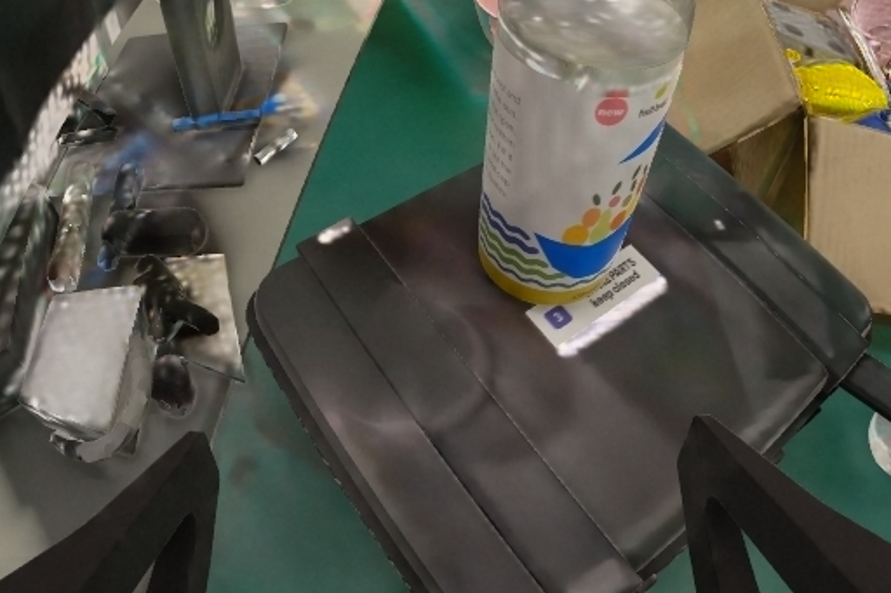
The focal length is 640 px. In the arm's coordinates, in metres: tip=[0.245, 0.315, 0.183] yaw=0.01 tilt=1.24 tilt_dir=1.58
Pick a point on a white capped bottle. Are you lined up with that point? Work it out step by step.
White capped bottle: at (545, 232)
Where the gripper would land, going straight down: (440, 573)
Offset right in the image: about 0.040 m
Offset up in the image: about 0.114 m
Image right, in the arm's axes = (cos(yaw), sin(yaw)) = (cos(0.01), sin(0.01)) = (1.000, 0.010)
Image up, in the arm's axes = (-sin(yaw), cos(yaw)) = (-0.010, 1.000)
Move = offset right * image right + offset up * image up = 0.040 * (1.000, 0.010) + 0.114 * (-0.010, 1.000) = (0.039, 0.114) m
Target = tip + move = (0.245, 0.315) + (0.039, 0.114) = (0.284, 0.429) m
Length of the move = sqrt(0.039^2 + 0.114^2) = 0.120 m
Lined up (within 0.02 m)? 0.120 >= 0.02, so no
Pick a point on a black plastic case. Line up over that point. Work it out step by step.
Black plastic case: at (474, 468)
Where the gripper would land, going straight down: (440, 573)
Offset right in the image: about 0.013 m
Offset up in the image: about 0.040 m
Image right, in the arm's axes = (cos(yaw), sin(yaw)) = (cos(0.01), sin(0.01)) = (1.000, 0.010)
Image up, in the arm's axes = (-sin(yaw), cos(yaw)) = (-0.010, 1.000)
Move = offset right * image right + offset up * image up = 0.013 * (1.000, 0.010) + 0.040 * (-0.010, 1.000) = (0.013, 0.040) m
Target = tip + move = (0.245, 0.315) + (0.013, 0.040) = (0.258, 0.355) m
Length of the move = sqrt(0.013^2 + 0.040^2) = 0.042 m
Already lined up (within 0.02 m)? 0.042 >= 0.02, so no
